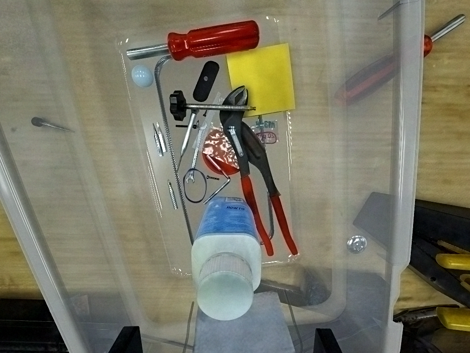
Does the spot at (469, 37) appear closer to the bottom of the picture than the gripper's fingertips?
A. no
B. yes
A

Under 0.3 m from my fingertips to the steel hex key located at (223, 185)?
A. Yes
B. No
A

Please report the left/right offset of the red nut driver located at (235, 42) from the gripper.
0.004 m right

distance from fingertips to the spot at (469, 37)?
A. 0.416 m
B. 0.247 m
A

